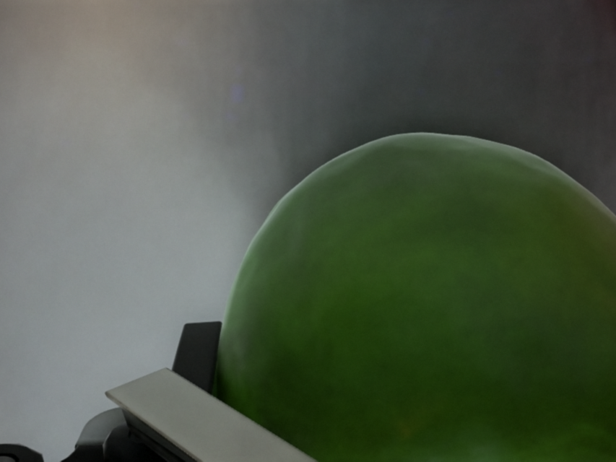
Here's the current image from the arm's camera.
**Give me the depth of point 403,138.
[A] 14 centimetres
[B] 5 centimetres
[C] 8 centimetres**
A

**Can you tell how far point 258,133 is from the camera?
[A] 71 centimetres
[B] 35 centimetres
[C] 18 centimetres**
C

**Tell me which of point 87,299 and point 152,377 sits nearer to the lens.
[A] point 87,299
[B] point 152,377**
B

**Which sits in front relative to the camera, point 363,84 or point 564,389?
[A] point 564,389
[B] point 363,84**
A

**Tell me the distance from the camera to point 565,424.
[A] 6 centimetres
[B] 11 centimetres
[C] 20 centimetres**
B

**what is distance between point 564,389 and point 152,377
[A] 10 centimetres
[B] 5 centimetres**
B

